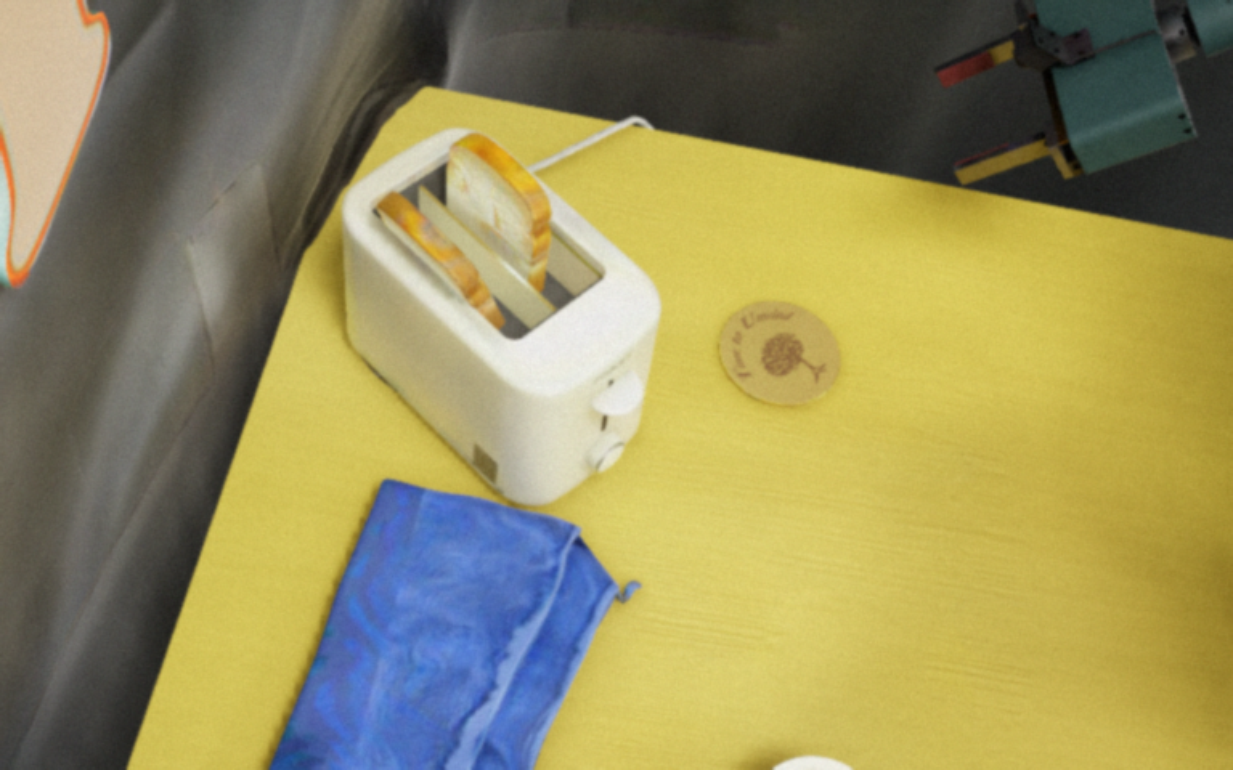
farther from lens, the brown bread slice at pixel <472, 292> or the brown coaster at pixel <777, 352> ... brown coaster
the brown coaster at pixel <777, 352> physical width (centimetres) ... 9.7
